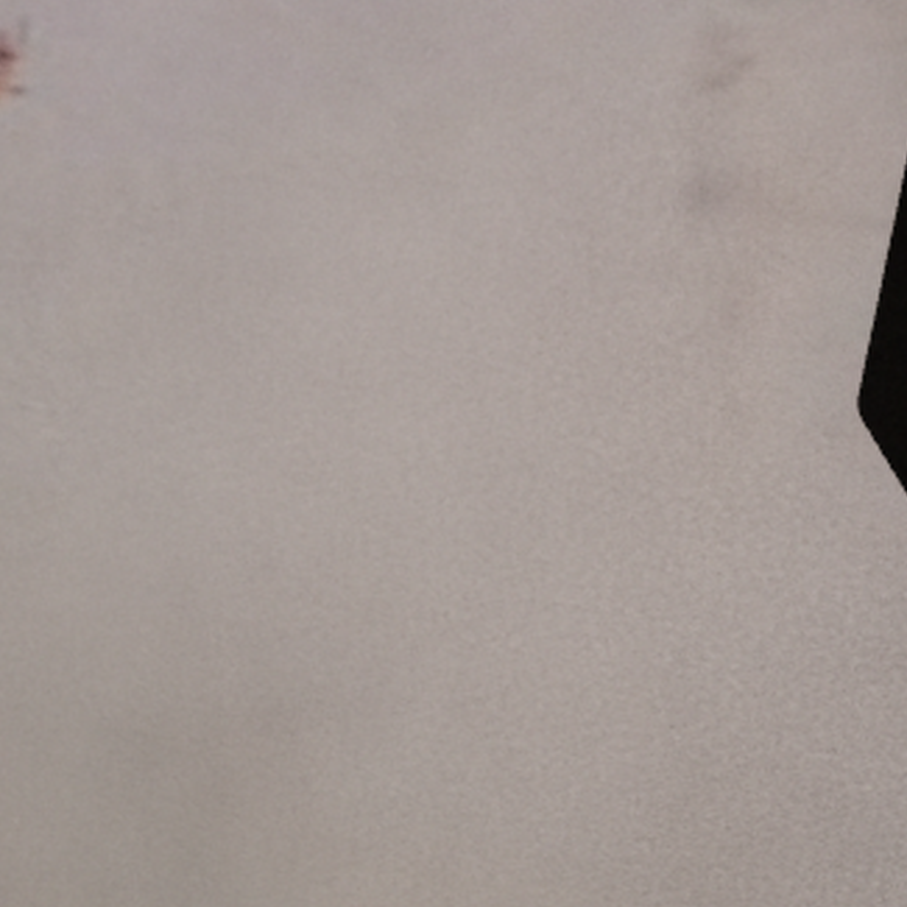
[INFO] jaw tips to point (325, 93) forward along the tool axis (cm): 10
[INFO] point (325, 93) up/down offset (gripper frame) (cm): down 3
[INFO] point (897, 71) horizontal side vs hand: right
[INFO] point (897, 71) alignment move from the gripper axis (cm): right 7, down 3
